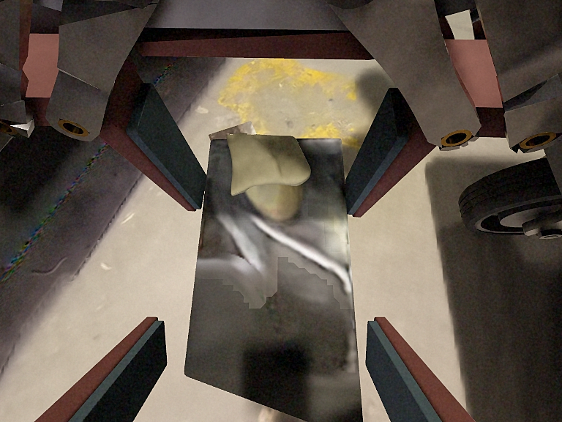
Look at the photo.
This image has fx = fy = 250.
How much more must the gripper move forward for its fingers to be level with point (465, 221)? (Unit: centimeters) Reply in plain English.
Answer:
24 cm.
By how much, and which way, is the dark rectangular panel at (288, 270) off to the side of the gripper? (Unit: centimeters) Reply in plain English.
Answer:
Should be 1 cm right.
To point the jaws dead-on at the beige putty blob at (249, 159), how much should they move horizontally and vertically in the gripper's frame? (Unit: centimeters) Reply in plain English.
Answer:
You'd move 1 cm left and 7 cm up.
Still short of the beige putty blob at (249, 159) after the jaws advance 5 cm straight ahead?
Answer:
Nope.
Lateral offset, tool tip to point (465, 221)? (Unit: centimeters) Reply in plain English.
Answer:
26 cm right, approximately.
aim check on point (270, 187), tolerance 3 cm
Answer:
Nope.
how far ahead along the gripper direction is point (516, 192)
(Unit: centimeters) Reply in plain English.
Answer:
17 cm in the pointing direction.
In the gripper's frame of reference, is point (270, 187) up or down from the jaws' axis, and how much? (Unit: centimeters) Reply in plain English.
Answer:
Move 6 cm up.
